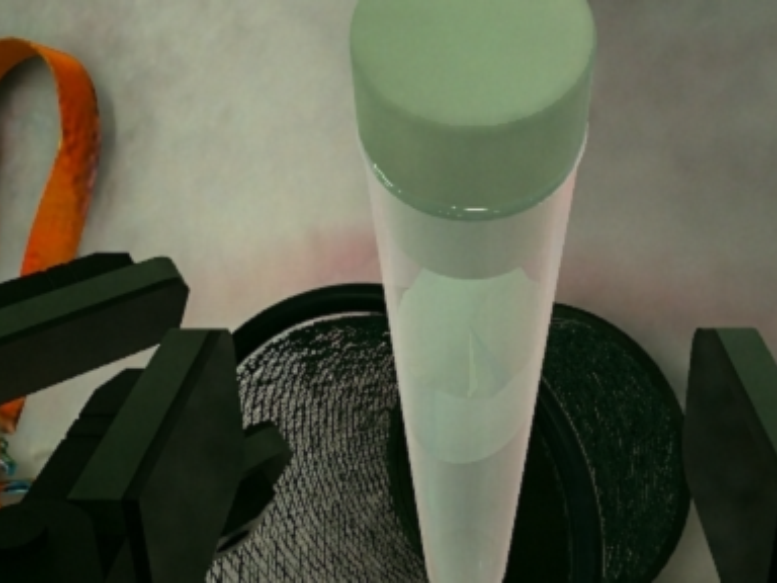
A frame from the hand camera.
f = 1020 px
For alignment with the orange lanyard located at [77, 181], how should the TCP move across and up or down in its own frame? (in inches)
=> Left: 5.0 in and down: 1.6 in
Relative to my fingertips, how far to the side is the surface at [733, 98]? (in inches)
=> Right: 2.6 in
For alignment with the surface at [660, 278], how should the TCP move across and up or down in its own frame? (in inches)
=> Right: 1.9 in and down: 1.6 in
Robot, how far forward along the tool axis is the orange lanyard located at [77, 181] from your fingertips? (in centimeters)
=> Approx. 20.3 cm
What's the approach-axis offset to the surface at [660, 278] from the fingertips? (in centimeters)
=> Approx. 12.4 cm
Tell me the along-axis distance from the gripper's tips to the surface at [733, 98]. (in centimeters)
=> Approx. 13.9 cm
